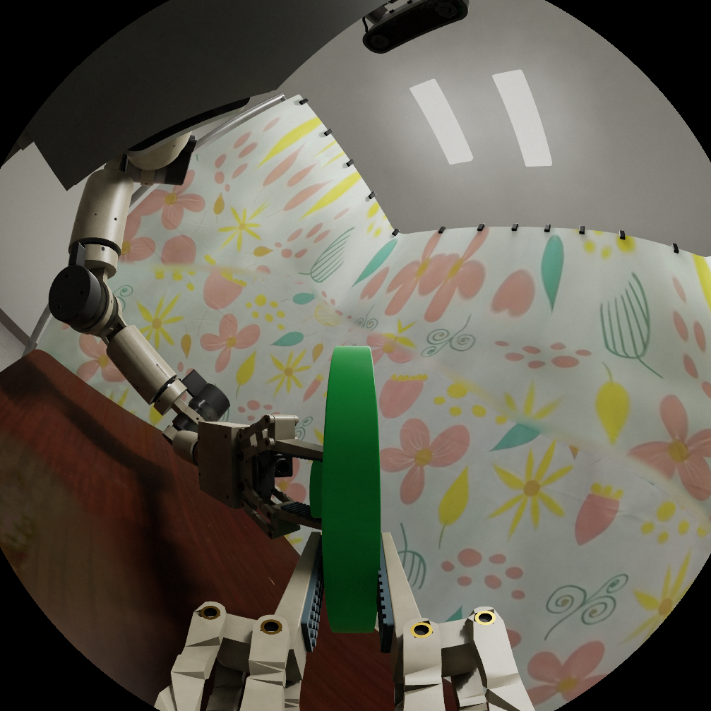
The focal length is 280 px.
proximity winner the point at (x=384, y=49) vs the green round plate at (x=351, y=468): the green round plate at (x=351, y=468)
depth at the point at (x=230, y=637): 4 cm
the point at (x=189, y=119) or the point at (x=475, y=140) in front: the point at (x=189, y=119)
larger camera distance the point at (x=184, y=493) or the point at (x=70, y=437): the point at (x=184, y=493)
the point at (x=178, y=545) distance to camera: 25 cm
